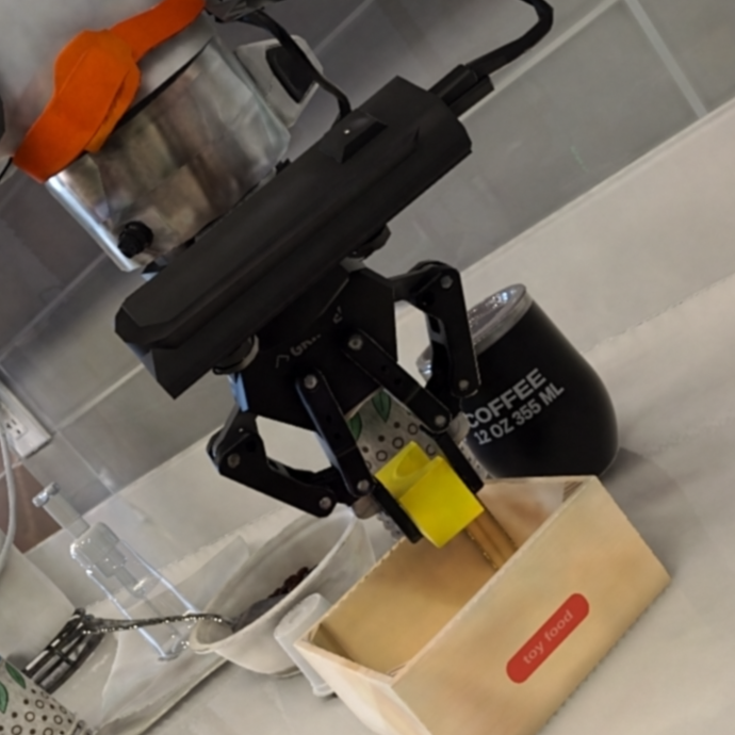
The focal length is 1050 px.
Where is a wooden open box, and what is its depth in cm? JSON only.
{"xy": [534, 567], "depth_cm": 45.5}
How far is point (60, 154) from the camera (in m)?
0.37
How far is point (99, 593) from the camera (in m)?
1.40
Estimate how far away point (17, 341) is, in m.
1.18
